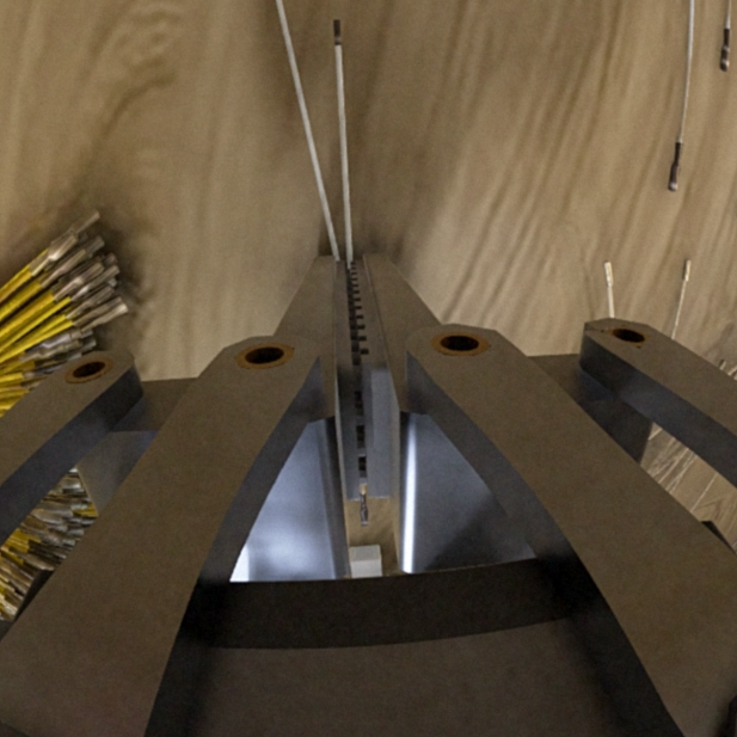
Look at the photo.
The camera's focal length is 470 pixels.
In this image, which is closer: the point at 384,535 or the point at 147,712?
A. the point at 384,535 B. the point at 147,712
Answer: B
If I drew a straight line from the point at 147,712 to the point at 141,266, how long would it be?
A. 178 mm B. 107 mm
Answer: B
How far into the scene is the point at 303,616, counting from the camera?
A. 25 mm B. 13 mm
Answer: A
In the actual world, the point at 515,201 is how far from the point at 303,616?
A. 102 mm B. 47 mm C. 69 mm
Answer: A
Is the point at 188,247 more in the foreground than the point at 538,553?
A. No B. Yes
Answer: A
